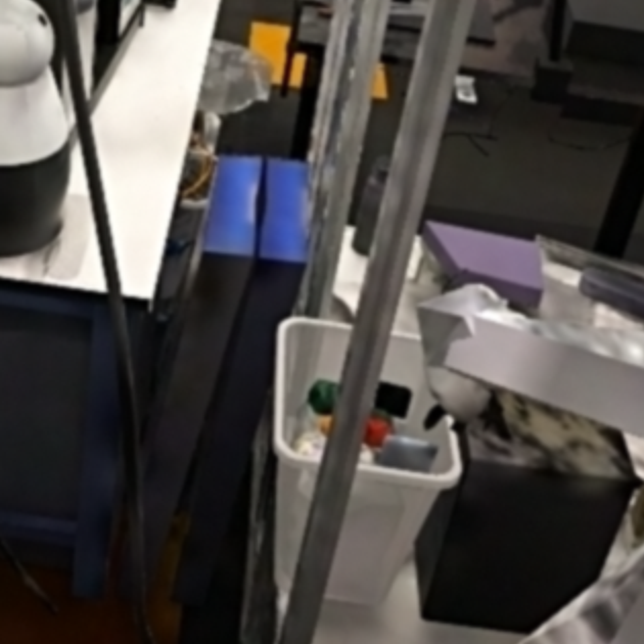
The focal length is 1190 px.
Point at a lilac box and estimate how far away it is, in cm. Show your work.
Pixel: (508, 277)
Endpoints: (433, 254), (541, 275)
Span in pixels = √((541 − 433)² + (275 − 254)²) = 110 px
Actual span ≈ 23.4 cm
Distance from the camera = focal length × actual span / span in pixels = 1190 × 23.4 / 110 = 253.1 cm
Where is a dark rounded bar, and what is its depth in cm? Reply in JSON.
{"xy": [620, 297], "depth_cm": 261.4}
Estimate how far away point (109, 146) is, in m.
2.74
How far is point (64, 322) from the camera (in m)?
2.41
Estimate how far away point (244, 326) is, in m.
2.26
